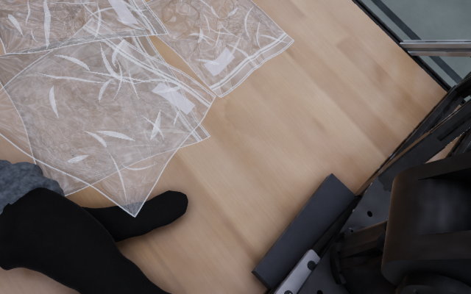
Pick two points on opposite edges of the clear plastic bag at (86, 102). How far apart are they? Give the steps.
Physical size ~ 15.6 cm
Edge pixels: (26, 67), (174, 153)
Size in pixels = sqrt((174 - 26)**2 + (153 - 67)**2) = 171 px
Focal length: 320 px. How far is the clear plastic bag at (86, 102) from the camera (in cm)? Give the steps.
Depth = focal length * physical size / size in pixels = 320 * 15.6 / 171 = 29.2 cm
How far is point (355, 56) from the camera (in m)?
0.48
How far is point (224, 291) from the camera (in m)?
0.28
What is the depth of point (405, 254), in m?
0.18
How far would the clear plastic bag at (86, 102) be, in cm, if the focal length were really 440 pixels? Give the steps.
Depth = focal length * physical size / size in pixels = 440 * 15.6 / 171 = 40.1 cm
